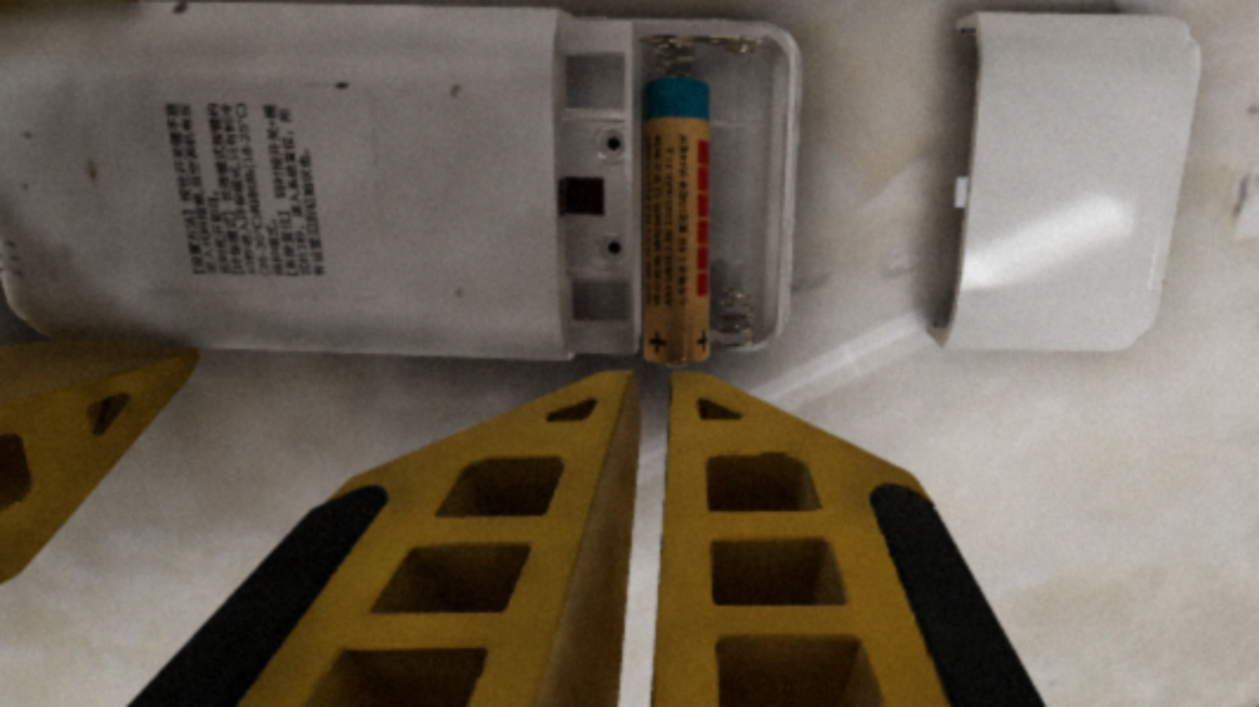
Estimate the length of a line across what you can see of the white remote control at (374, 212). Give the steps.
Physical size ≈ 5.3 cm
Edges: (372, 353), (379, 4)
Apparent size = √((379 − 372)² + (353 − 4)²) = 349 px
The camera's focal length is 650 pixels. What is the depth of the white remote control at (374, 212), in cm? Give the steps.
Distance from the camera = focal length × physical size ÷ apparent size = 650 × 5.3 ÷ 349 = 9.9 cm
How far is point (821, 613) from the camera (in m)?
0.05
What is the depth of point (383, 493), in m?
0.06
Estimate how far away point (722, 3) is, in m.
0.11
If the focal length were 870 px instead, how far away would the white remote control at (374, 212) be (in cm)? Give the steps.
Distance from the camera = focal length × physical size ÷ apparent size = 870 × 5.3 ÷ 349 = 13.2 cm
